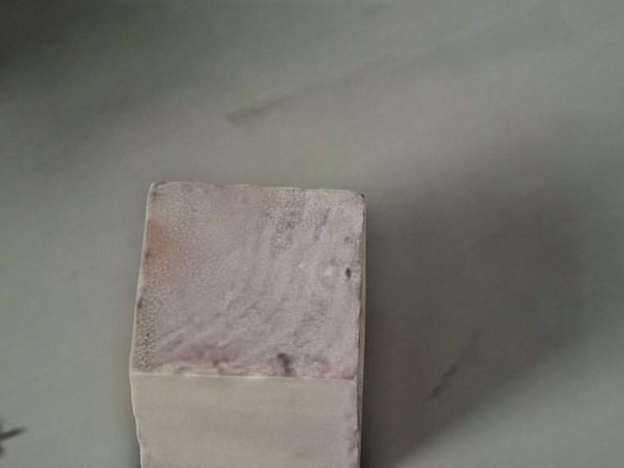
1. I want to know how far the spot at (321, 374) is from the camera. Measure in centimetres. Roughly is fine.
Approx. 34 centimetres
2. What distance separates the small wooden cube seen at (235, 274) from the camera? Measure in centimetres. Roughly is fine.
Approx. 35 centimetres
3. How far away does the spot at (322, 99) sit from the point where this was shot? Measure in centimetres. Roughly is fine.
Approx. 43 centimetres
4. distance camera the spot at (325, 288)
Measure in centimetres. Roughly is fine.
Approx. 35 centimetres
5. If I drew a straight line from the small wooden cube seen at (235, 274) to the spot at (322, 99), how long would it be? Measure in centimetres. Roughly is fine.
Approx. 8 centimetres
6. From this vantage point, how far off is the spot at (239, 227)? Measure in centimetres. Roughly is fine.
Approx. 36 centimetres
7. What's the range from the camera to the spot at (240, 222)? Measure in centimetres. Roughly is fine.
Approx. 36 centimetres
